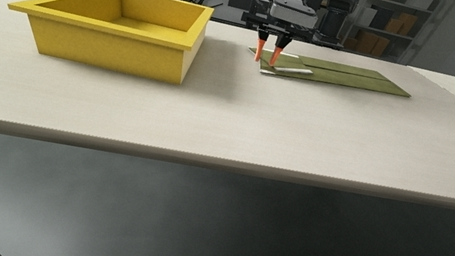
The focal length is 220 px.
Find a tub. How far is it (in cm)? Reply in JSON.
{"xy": [100, 41], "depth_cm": 36.4}
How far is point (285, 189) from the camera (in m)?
1.226
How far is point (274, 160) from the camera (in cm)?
29.5
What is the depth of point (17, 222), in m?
0.829
